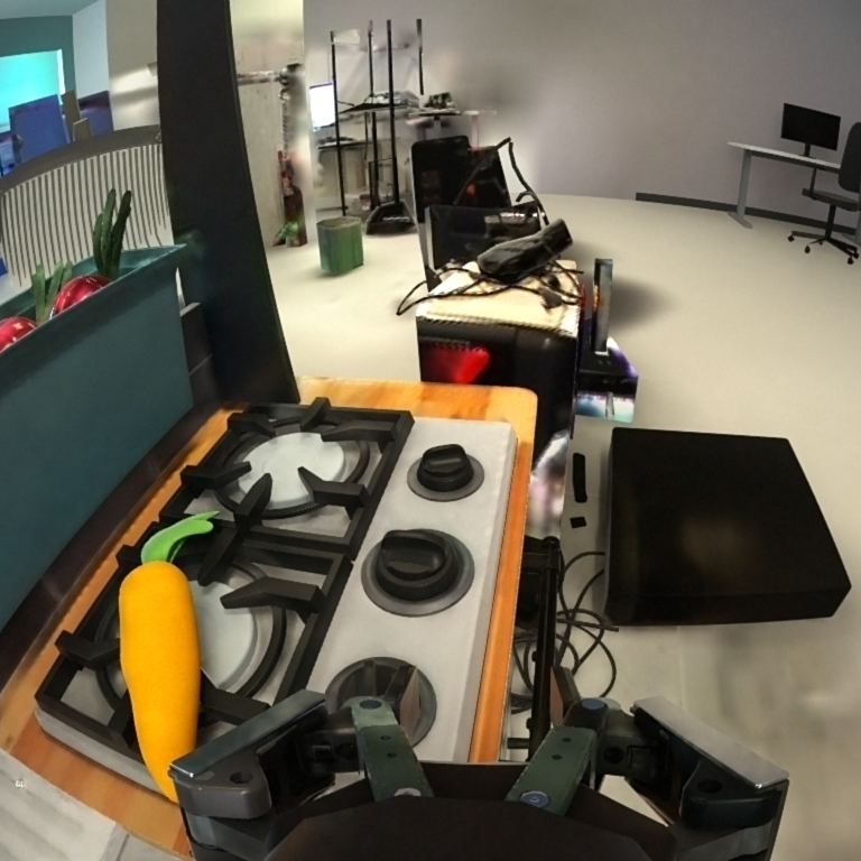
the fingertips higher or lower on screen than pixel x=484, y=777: higher
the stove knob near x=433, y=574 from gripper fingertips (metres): 0.075
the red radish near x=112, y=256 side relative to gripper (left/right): left
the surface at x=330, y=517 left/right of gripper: left
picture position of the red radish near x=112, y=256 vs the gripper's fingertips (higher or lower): higher
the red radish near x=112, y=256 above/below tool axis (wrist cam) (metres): up 0.219
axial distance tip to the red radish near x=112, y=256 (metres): 0.058
